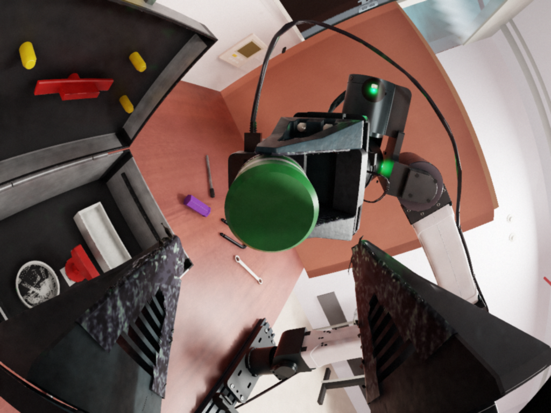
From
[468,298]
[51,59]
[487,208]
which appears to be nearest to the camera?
[51,59]

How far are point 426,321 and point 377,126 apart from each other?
0.766ft

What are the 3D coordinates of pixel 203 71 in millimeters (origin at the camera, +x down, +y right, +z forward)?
(-441, -234, 722)

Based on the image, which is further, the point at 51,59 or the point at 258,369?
the point at 258,369

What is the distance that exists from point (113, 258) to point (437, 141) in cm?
92.6

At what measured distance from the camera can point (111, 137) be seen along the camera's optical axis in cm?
25.3

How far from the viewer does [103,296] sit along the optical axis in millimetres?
48

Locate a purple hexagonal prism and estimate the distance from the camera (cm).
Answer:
(205, 212), 57.1 cm

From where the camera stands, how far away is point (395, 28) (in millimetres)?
666

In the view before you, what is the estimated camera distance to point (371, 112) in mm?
235

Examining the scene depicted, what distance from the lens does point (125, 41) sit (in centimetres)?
14.7

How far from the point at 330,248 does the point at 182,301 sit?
2.109 feet

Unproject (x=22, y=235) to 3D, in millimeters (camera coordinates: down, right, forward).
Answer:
(32, -274, 175)

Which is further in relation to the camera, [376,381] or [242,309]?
[242,309]

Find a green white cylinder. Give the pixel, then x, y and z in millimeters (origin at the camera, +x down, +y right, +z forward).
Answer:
[284,215], at (4, 4, 116)

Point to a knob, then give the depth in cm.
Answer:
(77, 268), 21.2 cm

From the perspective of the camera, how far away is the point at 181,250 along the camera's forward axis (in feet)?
0.332

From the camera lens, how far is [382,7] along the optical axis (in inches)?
25.83

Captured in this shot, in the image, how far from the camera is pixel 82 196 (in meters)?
0.264

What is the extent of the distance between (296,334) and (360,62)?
842 mm
